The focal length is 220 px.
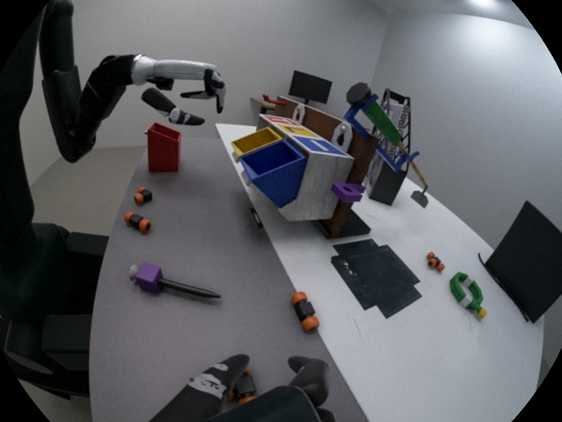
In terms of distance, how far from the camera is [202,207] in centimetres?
35.2

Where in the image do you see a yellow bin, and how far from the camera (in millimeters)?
[253,145], 380 millimeters

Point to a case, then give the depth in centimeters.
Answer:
(322,201), 31.3 centimeters

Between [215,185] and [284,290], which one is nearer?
[284,290]

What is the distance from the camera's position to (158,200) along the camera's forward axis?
0.34m

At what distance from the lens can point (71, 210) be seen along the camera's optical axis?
3.679 feet

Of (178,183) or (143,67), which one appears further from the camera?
(178,183)

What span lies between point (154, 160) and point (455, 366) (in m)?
0.65

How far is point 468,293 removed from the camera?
298 millimetres

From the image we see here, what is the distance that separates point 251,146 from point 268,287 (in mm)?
250

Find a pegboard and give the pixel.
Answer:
[352, 190]

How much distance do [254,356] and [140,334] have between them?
0.379 feet

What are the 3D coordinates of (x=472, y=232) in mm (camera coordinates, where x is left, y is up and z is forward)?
(-705, -78, 568)

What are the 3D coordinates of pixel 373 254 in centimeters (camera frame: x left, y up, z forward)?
(-16.2, -7.5, 34.8)

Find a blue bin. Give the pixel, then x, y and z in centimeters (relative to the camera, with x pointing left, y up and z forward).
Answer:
[280, 164], at (0.0, 7.4, 33.6)

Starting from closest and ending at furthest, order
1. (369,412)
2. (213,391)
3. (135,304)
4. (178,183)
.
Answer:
(213,391), (369,412), (135,304), (178,183)

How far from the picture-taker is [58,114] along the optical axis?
250 mm

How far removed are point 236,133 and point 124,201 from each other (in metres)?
0.57

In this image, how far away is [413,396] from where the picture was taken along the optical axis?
5.62 inches

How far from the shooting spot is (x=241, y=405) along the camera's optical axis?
0.06m

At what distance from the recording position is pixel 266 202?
41.2 cm
